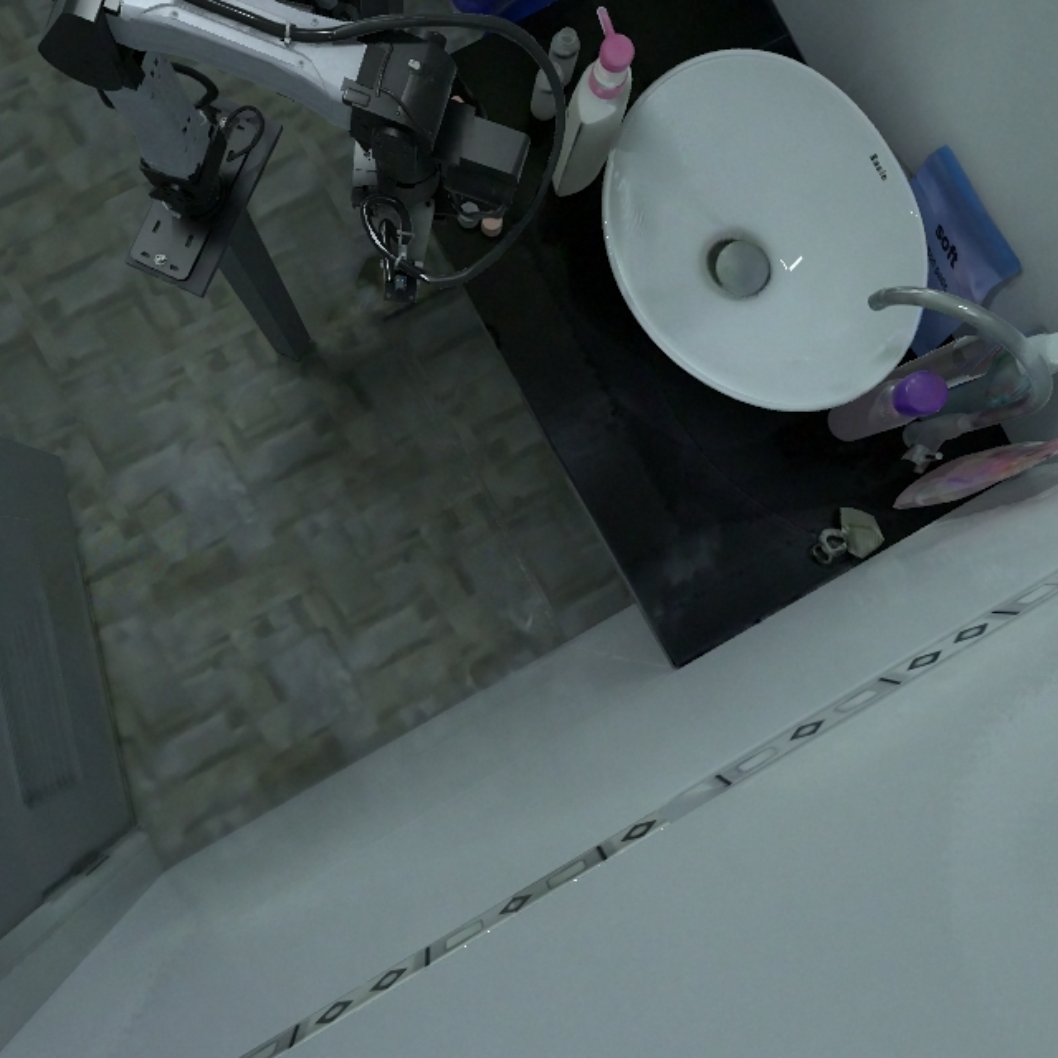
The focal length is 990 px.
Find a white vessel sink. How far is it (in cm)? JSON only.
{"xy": [686, 181], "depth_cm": 113.9}
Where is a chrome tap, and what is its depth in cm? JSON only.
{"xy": [971, 313], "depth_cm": 90.2}
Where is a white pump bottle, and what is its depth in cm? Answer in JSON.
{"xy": [609, 83], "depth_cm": 96.7}
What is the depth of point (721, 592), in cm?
117.3
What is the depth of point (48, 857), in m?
1.442
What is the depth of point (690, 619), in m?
1.168
